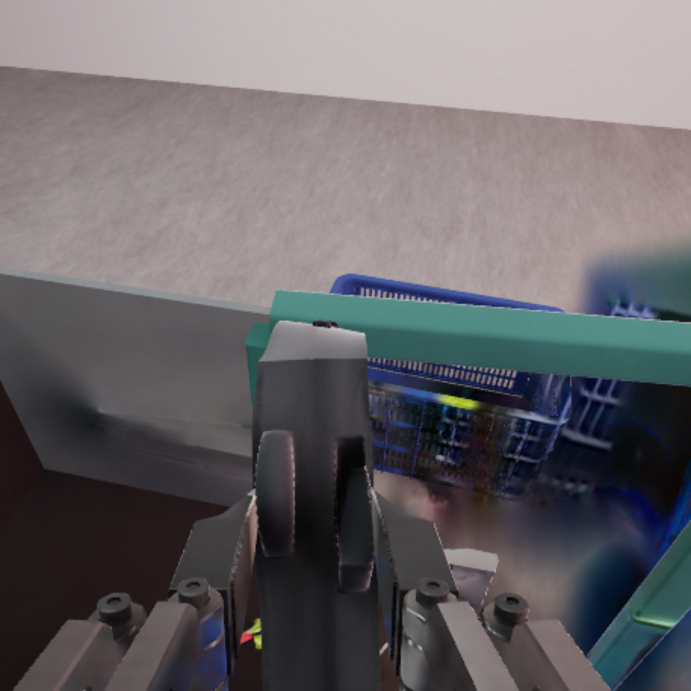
Input: Is the surface at (x=15, y=664) or is the surface at (x=112, y=534) the farther one from the camera?
Output: the surface at (x=112, y=534)
Input: Tell me the distance between the long black strip near (x=298, y=549) and the surface at (x=15, y=664). I need it in m. No need to be exact.
Output: 1.04 meters
Input: Quick one: depth of the long black strip near (x=298, y=549) (m)? No need to be exact.
Output: 0.16 meters
Input: Quick one: depth of the surface at (x=638, y=604) (m)? No need to be exact.
Output: 0.57 meters
Input: How much distance separates the camera from the surface at (x=410, y=631) (m)? No need to be exact.
Output: 0.10 meters
